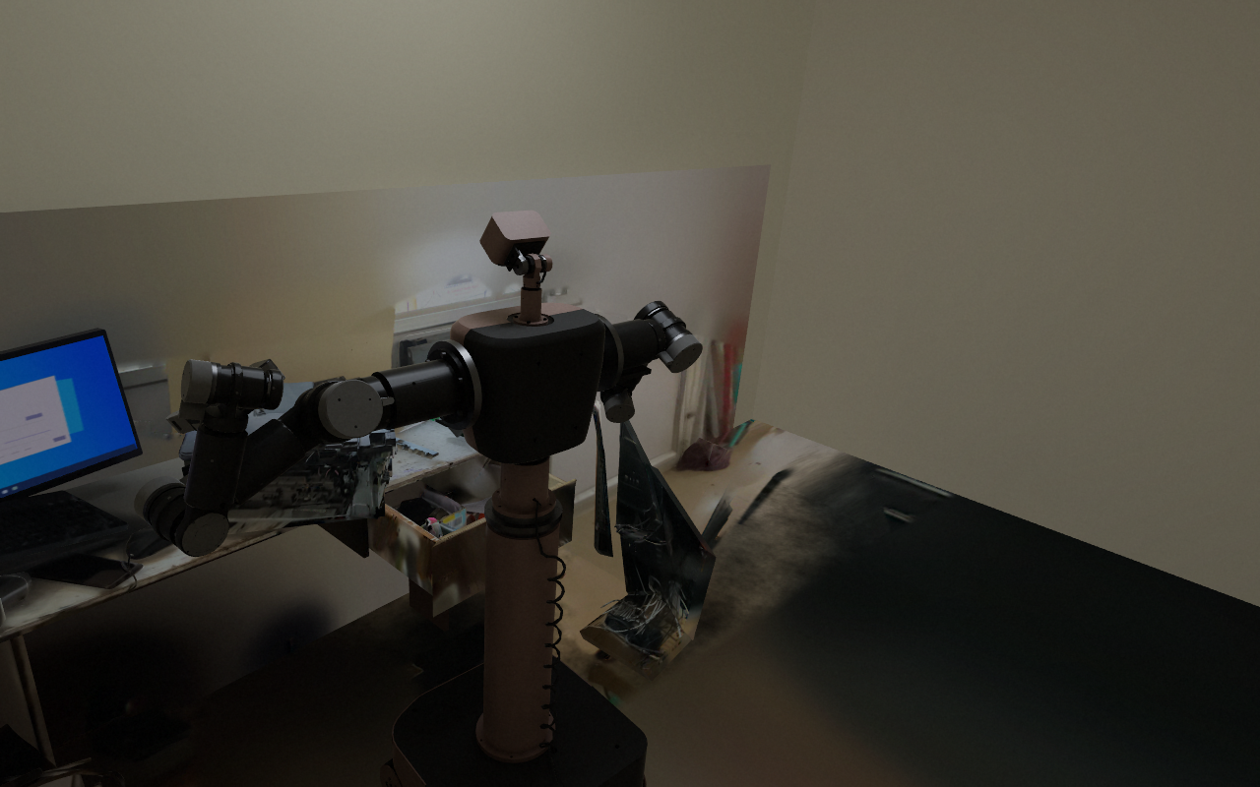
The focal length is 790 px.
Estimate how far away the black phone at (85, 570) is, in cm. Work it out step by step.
True span: about 18.0 cm
Endpoints: (40, 563), (130, 577)
Span in the image = sqrt((130 - 40)^2 + (577 - 563)^2) = 91 px
Distance from the camera = focal length * true span / span in the image = 790 * 18.0 / 91 = 156.3 cm
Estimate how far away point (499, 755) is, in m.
1.844
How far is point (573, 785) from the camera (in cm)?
179.7
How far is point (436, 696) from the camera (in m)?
2.014
